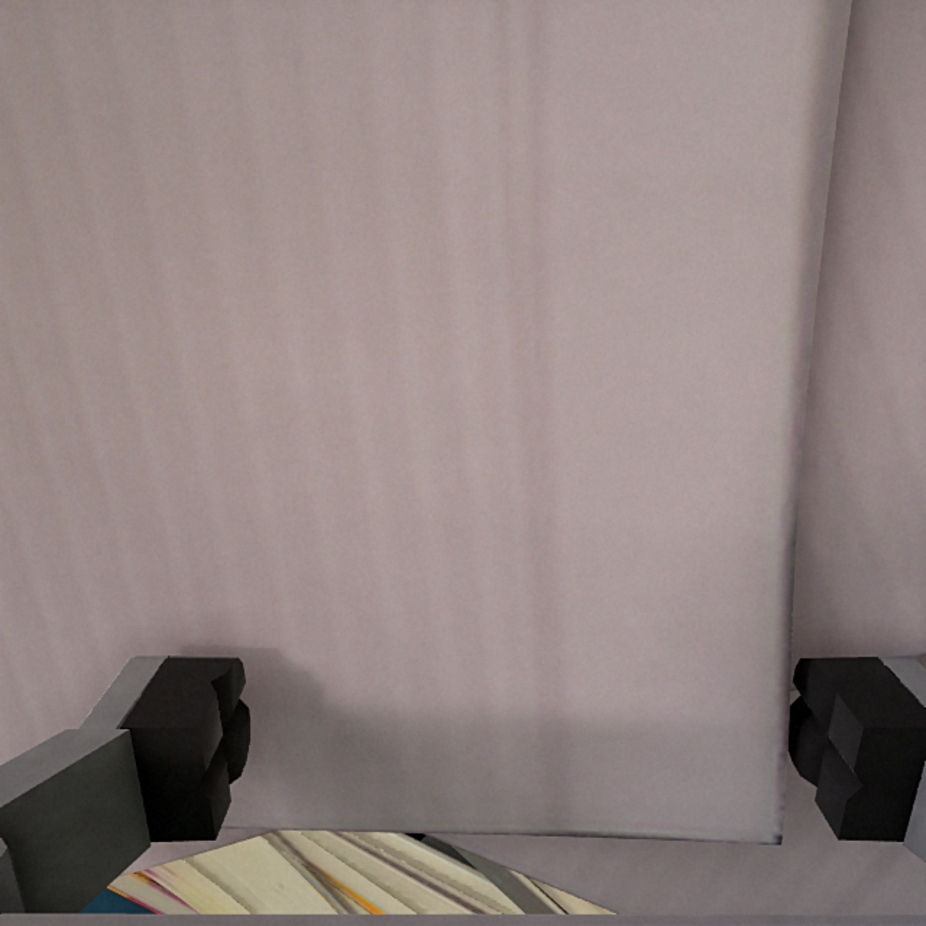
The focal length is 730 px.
Q1. Estimate how far the surface at (119, 235) sits to the left or right of the gripper tips. Report lengths in inches. Roughly is fine. Just the number. Count right as positive.
A1. -2

Q2. Are my finger tips less than 2 in off from the surface at (848, 858)? (Y/N)
A2. N

Q3. With respect to the gripper, is the surface at (12, 209) located on the left or on the right?
A3. left

